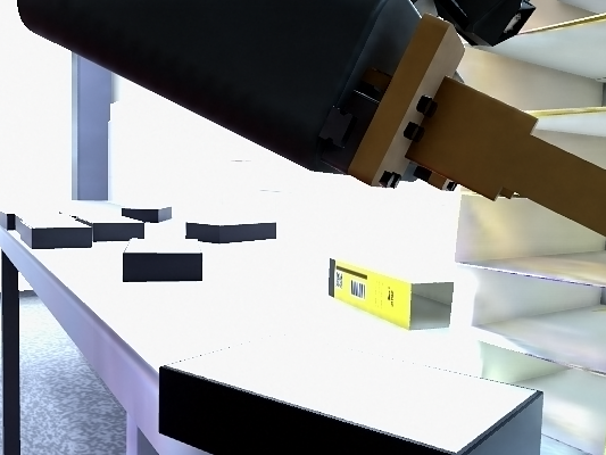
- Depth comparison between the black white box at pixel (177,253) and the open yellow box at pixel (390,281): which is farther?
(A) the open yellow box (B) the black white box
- B
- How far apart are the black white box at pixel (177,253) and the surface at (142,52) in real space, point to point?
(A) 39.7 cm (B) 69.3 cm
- B
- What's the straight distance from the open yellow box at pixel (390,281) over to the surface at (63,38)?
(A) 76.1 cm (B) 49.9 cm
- B
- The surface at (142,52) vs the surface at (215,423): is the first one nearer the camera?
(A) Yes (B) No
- A
